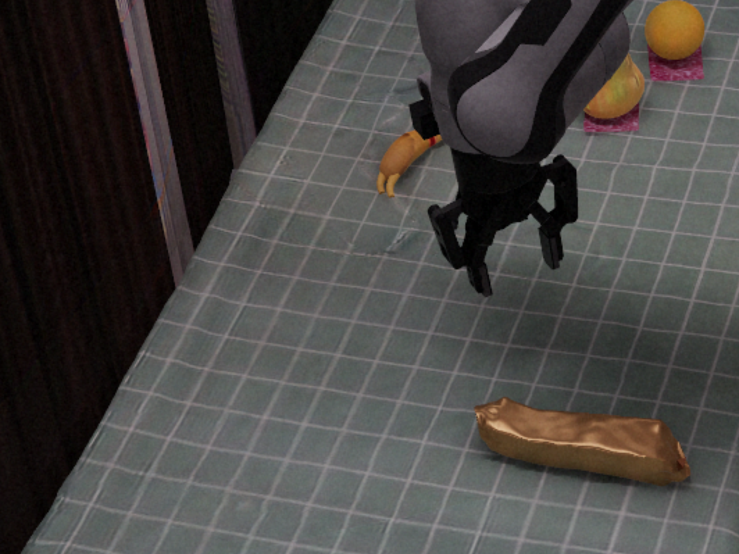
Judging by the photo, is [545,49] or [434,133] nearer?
[545,49]

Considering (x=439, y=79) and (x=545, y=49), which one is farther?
(x=439, y=79)

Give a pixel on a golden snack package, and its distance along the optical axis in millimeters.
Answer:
(586, 433), 1938 millimeters

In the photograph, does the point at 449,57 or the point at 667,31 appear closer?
the point at 449,57

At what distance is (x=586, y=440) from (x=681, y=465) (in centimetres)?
8.3

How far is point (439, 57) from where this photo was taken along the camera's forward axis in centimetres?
187.1

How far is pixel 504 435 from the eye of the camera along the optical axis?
6.424ft

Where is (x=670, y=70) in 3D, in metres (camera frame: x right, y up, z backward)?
(0.320, 0.220, -2.390)

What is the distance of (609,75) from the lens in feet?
6.005

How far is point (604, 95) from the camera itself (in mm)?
2303

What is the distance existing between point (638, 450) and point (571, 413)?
76 millimetres

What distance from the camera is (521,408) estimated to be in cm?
197.8

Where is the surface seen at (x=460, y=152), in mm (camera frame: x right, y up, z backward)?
(79, 108, -1937)

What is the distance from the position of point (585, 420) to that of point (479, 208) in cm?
20.8

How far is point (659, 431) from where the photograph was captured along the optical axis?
193.8 cm

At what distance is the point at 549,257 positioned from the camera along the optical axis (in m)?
2.045

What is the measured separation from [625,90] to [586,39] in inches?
24.31

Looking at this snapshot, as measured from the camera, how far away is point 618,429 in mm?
1940
